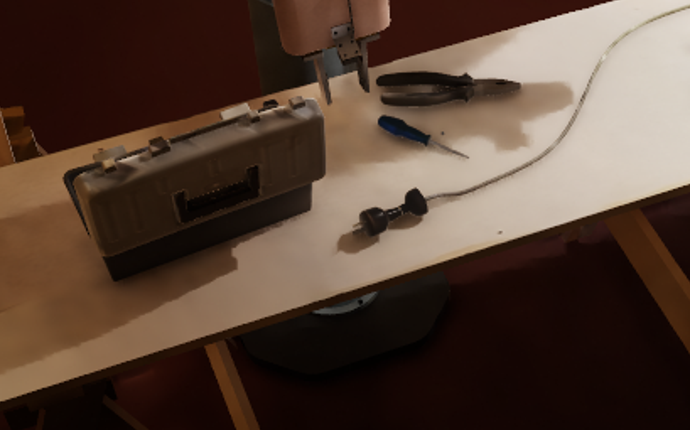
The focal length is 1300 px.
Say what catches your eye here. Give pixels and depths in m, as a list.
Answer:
- grey toolbox (172, 215): 1.641 m
- pliers (464, 85): 1.966 m

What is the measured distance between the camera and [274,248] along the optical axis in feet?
5.844

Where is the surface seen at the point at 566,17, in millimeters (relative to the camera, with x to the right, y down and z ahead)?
(354, -317, 2083)

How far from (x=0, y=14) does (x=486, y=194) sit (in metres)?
2.045

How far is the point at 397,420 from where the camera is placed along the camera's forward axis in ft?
8.262

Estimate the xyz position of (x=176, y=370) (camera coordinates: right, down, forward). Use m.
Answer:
(-0.339, 0.313, 2.641)

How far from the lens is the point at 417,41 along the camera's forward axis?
10.835 ft

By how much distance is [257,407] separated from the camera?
2.564 metres

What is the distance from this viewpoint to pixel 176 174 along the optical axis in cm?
158.3

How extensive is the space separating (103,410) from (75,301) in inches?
5.91

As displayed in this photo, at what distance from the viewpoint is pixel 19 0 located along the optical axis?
11.534ft

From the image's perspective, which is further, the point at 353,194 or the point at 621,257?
the point at 621,257

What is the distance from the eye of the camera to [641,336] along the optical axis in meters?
2.617

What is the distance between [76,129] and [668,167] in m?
1.721

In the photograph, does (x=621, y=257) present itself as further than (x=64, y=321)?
Yes

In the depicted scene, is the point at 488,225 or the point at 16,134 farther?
the point at 16,134

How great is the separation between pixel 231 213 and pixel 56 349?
28.7 centimetres

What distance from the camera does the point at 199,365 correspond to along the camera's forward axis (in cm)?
264.5
